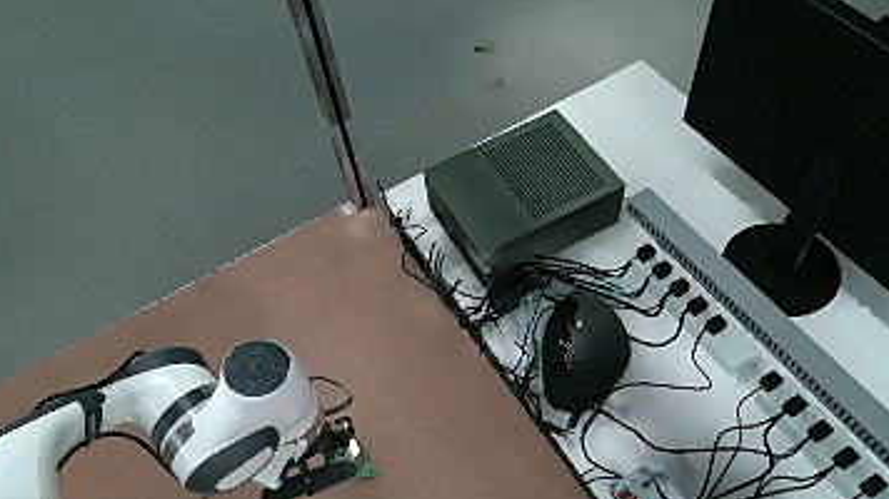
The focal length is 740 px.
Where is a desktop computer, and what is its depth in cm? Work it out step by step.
Position in the image: (550, 178)
Edge pixels: (447, 233), (599, 157)
Size in the image = sqrt((599 - 447)^2 + (233 - 157)^2) = 170 px
True size: about 31.6 cm
Distance = focal length * true size / size in the image = 740 * 31.6 / 170 = 137.6 cm
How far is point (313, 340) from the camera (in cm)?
135.1
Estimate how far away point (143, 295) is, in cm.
239.1
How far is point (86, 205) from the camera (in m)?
2.64
